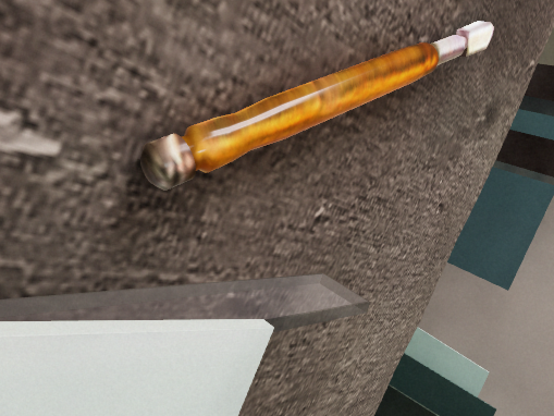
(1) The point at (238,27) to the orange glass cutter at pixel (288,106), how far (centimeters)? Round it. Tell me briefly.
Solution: Somewhere around 3 cm.
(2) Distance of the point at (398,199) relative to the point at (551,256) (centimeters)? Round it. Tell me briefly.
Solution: approx 119 cm
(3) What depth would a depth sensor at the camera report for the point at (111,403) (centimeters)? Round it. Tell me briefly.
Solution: Roughly 10 cm.
